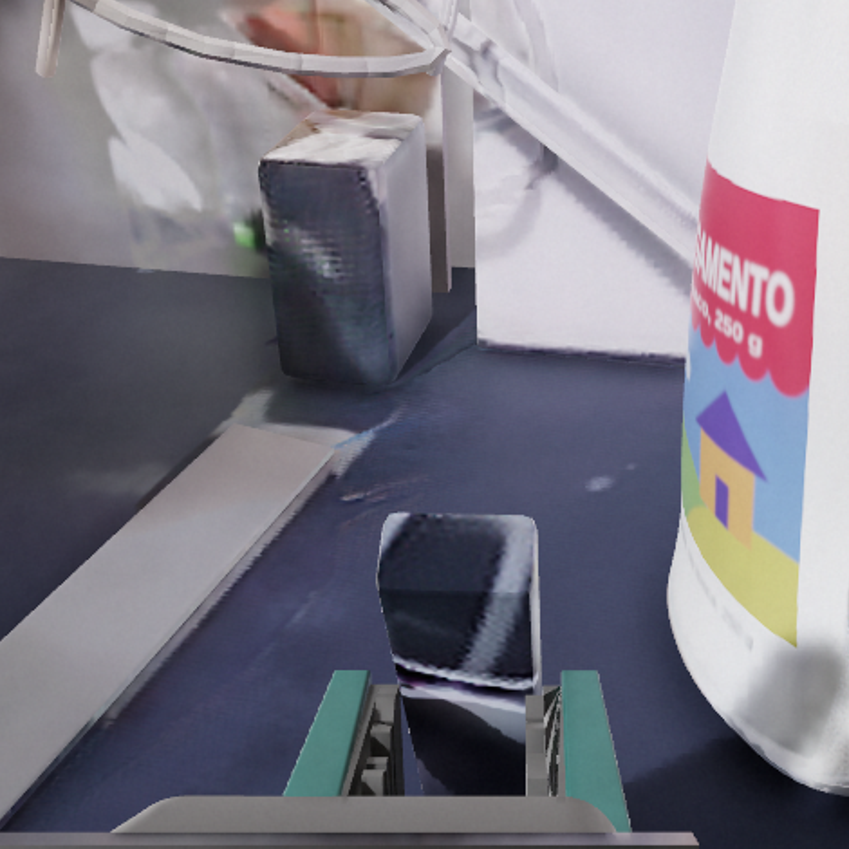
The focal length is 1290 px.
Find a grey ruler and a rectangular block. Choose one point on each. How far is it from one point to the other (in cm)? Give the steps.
Grey ruler: at (85, 622), depth ~ 26.7 cm
Rectangular block: at (336, 327), depth ~ 34.9 cm
Offset in the image plane ~ 8.5 cm
Depth offset = 34.9 - 26.7 = 8.2 cm
Straight-line distance = sqrt(offset in the image plane**2 + depth offset**2) = sqrt(8.5**2 + 8.2**2) = 11.8 cm
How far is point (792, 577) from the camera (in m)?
0.212
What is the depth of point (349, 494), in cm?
31.4
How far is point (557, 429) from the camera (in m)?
0.342
